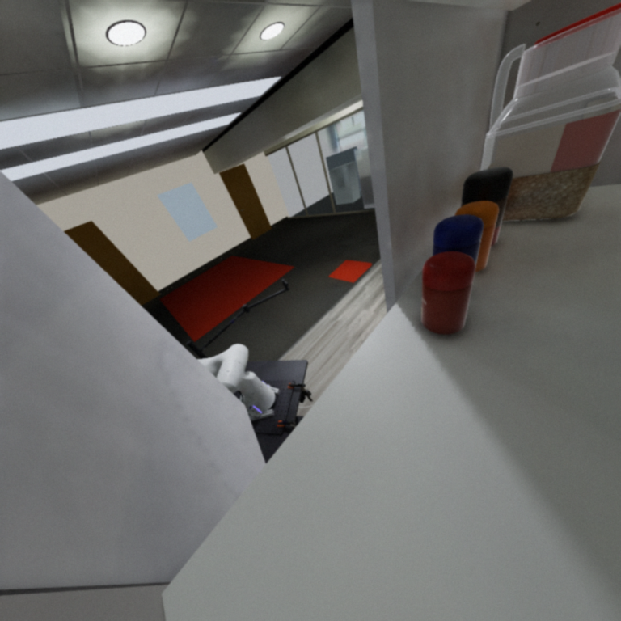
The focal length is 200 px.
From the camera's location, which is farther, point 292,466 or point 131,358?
point 131,358

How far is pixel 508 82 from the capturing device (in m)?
0.35

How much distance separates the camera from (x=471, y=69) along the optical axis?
0.29 m

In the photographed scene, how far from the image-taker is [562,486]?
0.12 metres

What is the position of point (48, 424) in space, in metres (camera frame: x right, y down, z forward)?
(-0.191, 0.083, 0.149)

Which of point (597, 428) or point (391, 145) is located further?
point (391, 145)

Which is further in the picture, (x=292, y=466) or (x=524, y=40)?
(x=524, y=40)

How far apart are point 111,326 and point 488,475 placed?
0.43 m

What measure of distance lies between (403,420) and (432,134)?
1.151 feet

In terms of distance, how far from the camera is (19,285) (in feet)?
0.64

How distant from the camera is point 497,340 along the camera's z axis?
20.6 centimetres

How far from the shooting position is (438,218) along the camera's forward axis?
361 mm

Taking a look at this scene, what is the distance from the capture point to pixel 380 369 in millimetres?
221

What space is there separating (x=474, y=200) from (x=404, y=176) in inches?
4.72

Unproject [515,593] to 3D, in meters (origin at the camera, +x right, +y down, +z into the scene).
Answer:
(0.105, 0.145, 0.105)

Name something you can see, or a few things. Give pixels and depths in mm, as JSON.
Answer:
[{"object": "red cylinder", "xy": [448, 268], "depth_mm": 183}]

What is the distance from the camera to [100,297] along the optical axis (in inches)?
11.89

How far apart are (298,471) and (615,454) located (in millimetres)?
212
